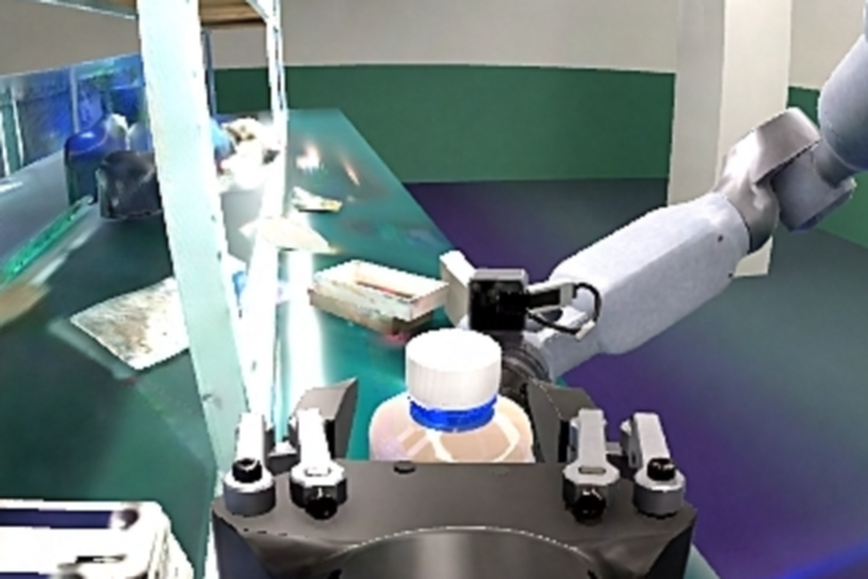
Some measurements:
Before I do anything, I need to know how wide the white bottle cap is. 3.5 centimetres
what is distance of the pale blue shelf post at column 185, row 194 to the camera 46.1 centimetres
